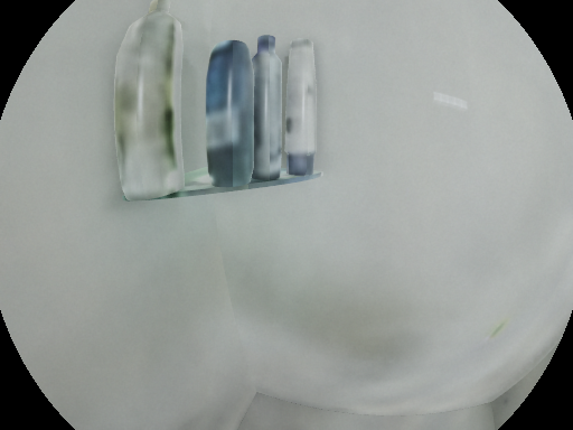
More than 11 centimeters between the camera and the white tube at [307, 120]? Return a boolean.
True

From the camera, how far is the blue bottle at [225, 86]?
About 18 centimeters.

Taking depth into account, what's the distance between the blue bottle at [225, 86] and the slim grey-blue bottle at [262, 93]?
About 5 centimeters.

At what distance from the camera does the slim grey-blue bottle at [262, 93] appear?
About 22 centimeters.

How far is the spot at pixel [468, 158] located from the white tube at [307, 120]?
About 28 centimeters.

